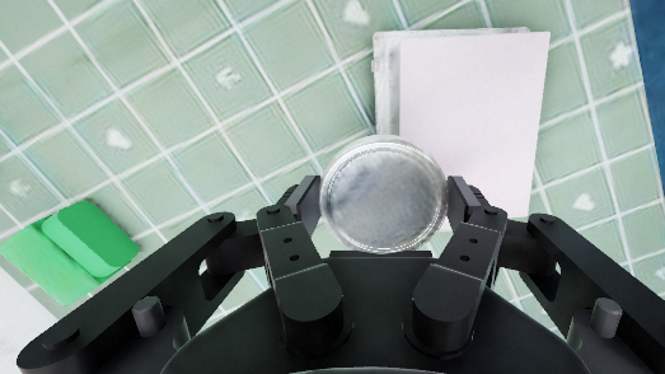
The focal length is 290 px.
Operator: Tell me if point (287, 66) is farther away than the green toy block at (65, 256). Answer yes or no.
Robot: no
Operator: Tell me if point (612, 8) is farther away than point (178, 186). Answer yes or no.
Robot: no
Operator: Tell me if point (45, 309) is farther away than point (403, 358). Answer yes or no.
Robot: yes
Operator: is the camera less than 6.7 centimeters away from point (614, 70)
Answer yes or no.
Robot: no
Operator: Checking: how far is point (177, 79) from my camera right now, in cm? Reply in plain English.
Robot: Point (177, 79) has a depth from the camera of 22.0 centimeters.
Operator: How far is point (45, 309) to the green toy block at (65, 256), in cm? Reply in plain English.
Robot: The 3D distance between point (45, 309) and the green toy block at (65, 256) comes to 11.6 centimeters.
